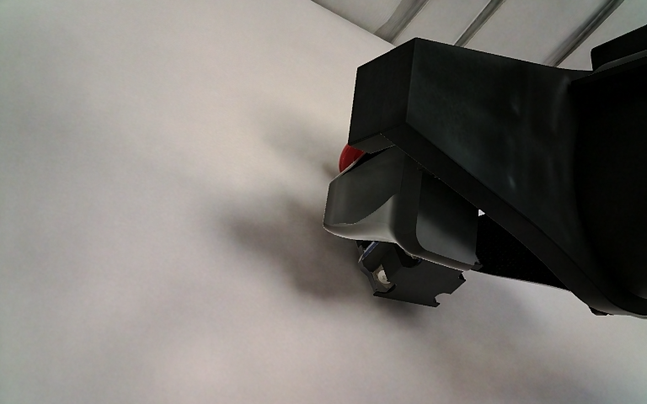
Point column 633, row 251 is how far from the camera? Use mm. 120 mm
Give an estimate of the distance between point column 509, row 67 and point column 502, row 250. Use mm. 114 mm
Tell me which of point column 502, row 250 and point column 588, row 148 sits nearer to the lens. Point column 588, row 148
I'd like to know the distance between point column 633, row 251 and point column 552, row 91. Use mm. 42 mm
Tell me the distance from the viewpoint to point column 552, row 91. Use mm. 127 mm
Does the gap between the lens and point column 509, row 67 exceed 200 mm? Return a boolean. False
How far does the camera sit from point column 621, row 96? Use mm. 127 mm
